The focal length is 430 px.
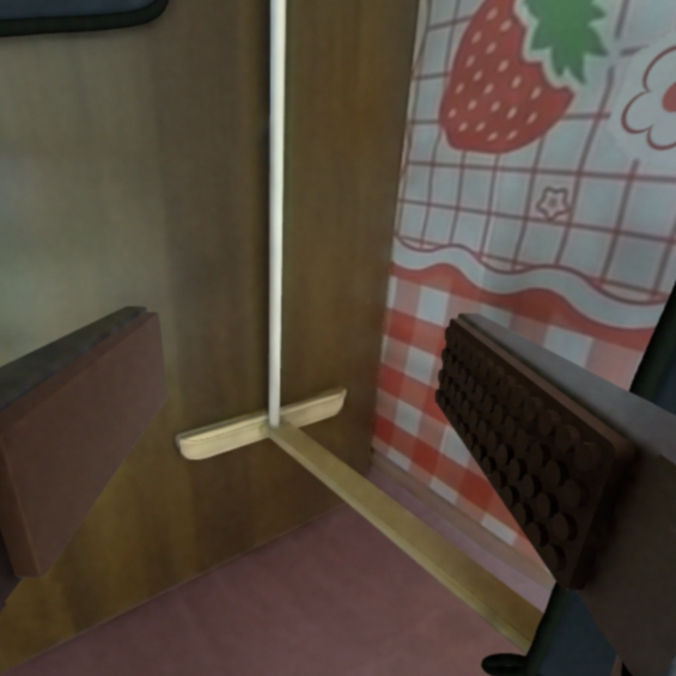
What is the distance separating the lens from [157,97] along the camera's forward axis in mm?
339

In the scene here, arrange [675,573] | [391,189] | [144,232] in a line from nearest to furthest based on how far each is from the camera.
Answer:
1. [675,573]
2. [144,232]
3. [391,189]

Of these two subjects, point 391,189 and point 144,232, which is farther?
point 391,189

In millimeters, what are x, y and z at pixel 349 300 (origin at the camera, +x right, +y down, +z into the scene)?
(11, -41, 532)

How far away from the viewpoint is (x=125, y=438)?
7.0 cm

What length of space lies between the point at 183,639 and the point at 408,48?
2.195ft

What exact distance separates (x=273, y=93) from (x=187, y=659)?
0.549m

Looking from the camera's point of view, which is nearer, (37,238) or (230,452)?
(37,238)

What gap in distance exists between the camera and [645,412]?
0.052 metres

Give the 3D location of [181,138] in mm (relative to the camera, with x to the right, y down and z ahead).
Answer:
(-129, -158, 358)

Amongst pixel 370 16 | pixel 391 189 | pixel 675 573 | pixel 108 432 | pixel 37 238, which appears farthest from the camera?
pixel 391 189

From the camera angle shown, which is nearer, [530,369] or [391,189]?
[530,369]

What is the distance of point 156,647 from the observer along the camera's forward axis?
415 mm

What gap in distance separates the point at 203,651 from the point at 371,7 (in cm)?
66.2

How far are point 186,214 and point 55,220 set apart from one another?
0.102 metres

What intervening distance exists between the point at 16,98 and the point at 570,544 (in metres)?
0.378

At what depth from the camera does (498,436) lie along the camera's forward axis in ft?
0.228

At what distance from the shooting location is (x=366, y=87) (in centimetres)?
46.5

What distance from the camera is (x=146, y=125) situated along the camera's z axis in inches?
13.32

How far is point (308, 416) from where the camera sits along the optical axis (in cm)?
51.1

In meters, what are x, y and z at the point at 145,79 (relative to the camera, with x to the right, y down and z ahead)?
(-0.145, -0.189, 0.331)

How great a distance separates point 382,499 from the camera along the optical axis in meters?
0.375

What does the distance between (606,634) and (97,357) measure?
0.241ft
